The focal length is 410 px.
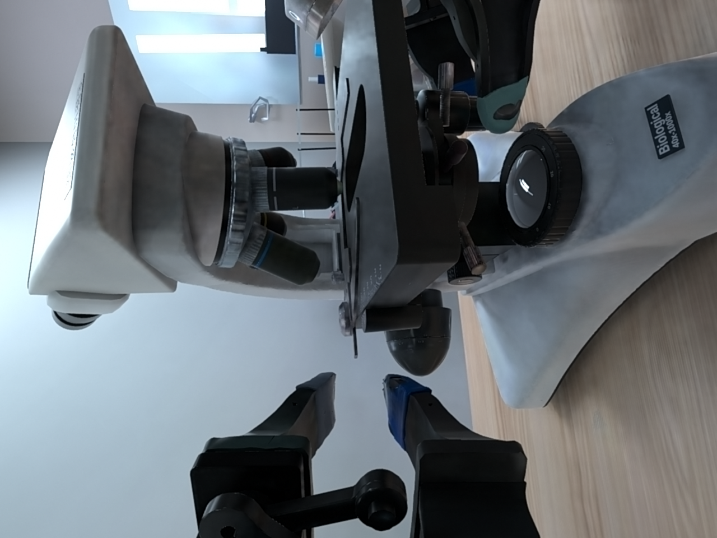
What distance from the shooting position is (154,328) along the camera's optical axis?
4.496 feet

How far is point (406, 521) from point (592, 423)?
804mm

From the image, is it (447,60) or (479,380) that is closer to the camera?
(447,60)

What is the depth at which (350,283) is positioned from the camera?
0.209 m

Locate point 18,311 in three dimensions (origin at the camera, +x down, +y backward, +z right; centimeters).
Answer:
(14.6, -139.6, -115.8)

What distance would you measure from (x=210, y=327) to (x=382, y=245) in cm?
137.3

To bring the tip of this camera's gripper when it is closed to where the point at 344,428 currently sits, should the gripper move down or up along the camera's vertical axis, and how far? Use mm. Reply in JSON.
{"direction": "down", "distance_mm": 387}

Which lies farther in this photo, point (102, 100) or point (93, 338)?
point (93, 338)

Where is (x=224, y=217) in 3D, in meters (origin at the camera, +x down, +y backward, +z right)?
(-0.024, -0.192, -0.063)

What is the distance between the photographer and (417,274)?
0.124m

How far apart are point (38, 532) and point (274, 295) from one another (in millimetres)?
1031

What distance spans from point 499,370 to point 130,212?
309 mm

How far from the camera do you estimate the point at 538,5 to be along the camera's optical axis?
0.203 meters

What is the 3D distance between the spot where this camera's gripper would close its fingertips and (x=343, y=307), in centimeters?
3.6

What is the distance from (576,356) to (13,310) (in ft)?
5.684

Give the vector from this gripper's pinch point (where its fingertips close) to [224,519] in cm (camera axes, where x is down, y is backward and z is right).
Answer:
(0.2, 10.9, -3.0)

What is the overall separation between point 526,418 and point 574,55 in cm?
32.5

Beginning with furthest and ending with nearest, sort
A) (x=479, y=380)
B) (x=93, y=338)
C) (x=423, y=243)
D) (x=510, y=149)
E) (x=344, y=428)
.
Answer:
1. (x=93, y=338)
2. (x=344, y=428)
3. (x=479, y=380)
4. (x=510, y=149)
5. (x=423, y=243)

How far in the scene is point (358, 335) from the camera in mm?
1392

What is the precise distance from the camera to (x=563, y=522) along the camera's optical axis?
1.156 ft

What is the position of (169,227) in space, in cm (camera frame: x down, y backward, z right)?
(-1.8, -17.4, -8.0)

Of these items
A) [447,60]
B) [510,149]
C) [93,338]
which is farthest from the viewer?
[93,338]

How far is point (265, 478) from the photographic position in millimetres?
107

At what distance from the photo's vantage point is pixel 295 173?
0.203m

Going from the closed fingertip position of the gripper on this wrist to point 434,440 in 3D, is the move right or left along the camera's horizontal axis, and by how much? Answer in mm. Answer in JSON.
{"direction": "right", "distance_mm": 21}

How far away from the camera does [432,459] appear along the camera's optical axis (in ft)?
0.365
